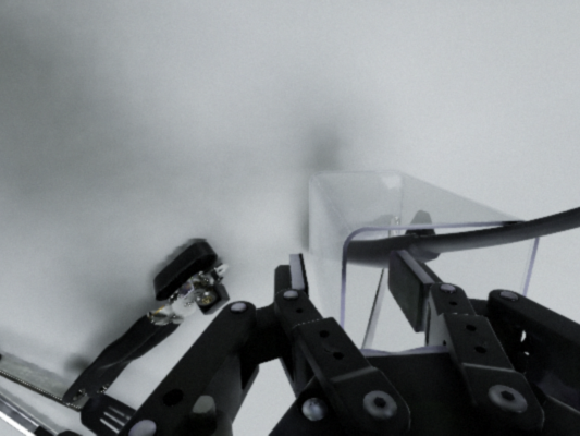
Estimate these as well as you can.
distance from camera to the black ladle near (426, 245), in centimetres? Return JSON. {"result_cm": 20.8}
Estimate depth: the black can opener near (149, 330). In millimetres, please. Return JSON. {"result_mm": 317}
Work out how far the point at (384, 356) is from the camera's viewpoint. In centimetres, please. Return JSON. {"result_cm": 9.0}
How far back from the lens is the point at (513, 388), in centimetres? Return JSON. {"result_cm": 6.8}
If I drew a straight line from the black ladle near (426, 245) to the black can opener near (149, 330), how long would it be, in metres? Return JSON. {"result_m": 0.259}
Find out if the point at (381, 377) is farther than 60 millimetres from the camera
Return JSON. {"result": true}
